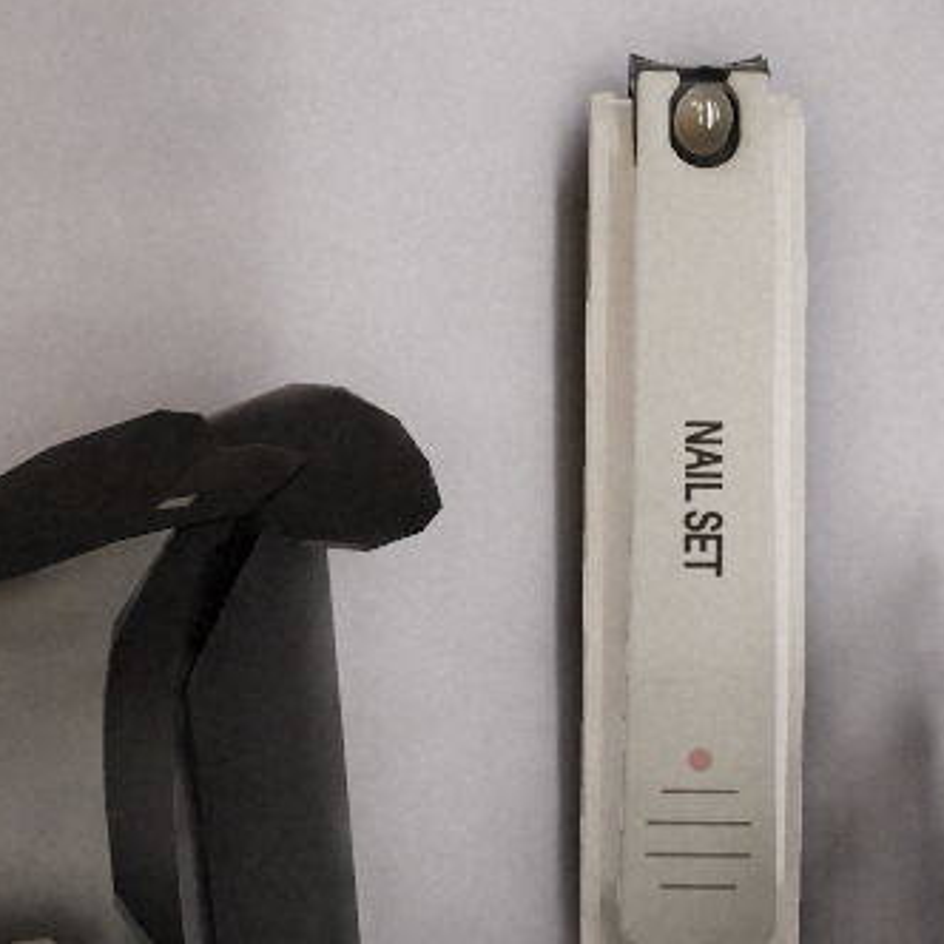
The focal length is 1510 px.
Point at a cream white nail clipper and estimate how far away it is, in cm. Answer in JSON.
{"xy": [658, 305], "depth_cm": 10.5}
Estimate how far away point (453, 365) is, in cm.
11.9
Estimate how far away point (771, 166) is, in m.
0.106
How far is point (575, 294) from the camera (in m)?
0.119
